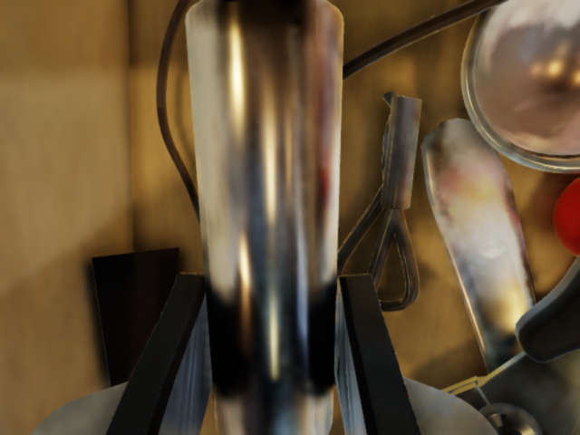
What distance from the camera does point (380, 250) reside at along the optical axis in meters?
0.10

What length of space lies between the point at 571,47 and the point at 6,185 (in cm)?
13.0

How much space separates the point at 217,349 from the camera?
68 mm

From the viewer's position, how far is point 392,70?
0.312 feet

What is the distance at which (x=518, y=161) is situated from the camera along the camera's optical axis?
2.77 inches

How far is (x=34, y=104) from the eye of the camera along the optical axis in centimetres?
8.5

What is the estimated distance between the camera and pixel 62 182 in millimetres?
94

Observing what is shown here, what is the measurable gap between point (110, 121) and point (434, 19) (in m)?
0.09

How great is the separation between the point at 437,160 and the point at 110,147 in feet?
0.31

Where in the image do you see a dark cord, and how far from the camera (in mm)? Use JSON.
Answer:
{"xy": [466, 12], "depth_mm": 68}

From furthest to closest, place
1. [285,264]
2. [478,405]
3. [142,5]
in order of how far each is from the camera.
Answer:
[142,5] → [478,405] → [285,264]

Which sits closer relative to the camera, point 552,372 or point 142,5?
point 552,372

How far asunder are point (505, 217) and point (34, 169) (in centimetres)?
11.4

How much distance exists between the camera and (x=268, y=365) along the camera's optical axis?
0.06 m

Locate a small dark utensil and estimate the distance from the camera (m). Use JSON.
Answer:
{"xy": [388, 198], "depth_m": 0.093}

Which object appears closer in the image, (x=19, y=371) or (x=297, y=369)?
(x=297, y=369)

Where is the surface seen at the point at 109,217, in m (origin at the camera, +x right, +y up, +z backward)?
(-0.055, 0.000, -0.111)

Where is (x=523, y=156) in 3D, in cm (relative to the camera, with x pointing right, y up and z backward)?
(4.5, 1.2, -6.9)

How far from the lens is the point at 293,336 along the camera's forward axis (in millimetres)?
63
